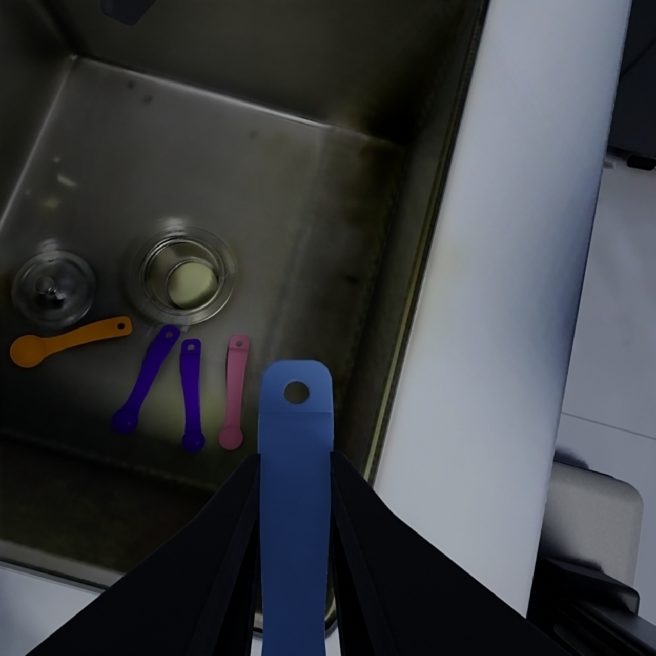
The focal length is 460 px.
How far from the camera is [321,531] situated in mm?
103

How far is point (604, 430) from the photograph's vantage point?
101.1 centimetres

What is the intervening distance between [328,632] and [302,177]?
1.301 feet

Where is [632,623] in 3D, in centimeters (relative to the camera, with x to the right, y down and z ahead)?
(40.5, 39.3, 61.0)

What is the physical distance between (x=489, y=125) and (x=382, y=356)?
14.2 cm

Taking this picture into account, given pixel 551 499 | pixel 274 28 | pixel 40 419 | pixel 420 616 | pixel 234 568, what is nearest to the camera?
pixel 420 616

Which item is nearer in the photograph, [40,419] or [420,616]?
[420,616]

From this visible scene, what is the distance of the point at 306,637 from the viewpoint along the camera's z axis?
0.10 m

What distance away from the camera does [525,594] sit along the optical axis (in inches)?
8.33

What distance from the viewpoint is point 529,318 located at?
0.24 metres

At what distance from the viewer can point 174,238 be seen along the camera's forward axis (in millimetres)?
454

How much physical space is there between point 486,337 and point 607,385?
0.97m

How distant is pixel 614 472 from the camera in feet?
3.27

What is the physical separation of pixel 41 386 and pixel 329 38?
1.301 ft

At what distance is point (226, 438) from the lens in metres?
0.42

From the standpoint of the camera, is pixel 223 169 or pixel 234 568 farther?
pixel 223 169

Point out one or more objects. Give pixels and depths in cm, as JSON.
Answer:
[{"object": "pink measuring spoon", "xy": [234, 369], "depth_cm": 42.6}, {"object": "blue measuring spoon", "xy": [287, 432], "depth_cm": 11.0}, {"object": "orange measuring spoon", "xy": [27, 352], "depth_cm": 41.4}, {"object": "purple measuring spoon", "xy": [190, 393], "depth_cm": 42.3}, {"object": "steel sink strainer", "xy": [67, 282], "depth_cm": 43.5}]

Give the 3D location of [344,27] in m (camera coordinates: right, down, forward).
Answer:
(0.013, -0.239, 0.365)
